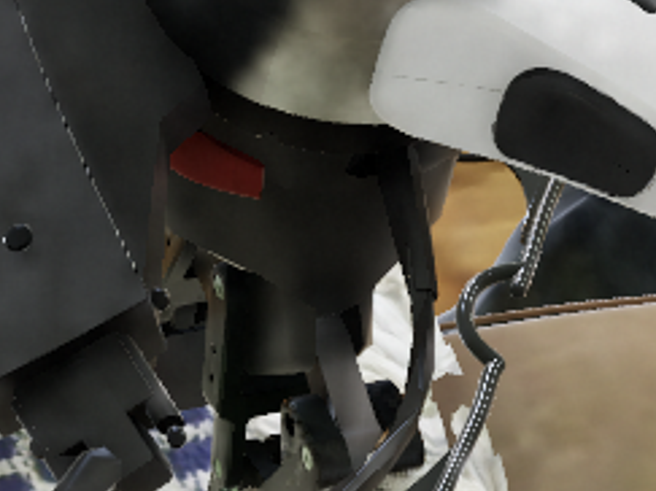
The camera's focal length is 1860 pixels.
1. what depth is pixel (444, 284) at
144.1 cm.
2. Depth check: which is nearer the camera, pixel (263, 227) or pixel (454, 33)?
Pixel (454, 33).
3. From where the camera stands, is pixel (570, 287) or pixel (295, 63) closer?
Pixel (295, 63).
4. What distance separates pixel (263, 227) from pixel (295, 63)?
5.4 cm.
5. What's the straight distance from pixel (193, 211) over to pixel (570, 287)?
69.1 cm.
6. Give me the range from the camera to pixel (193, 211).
40.6 cm.
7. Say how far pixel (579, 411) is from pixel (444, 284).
63.3 cm.
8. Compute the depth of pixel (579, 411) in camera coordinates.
80.9 cm.
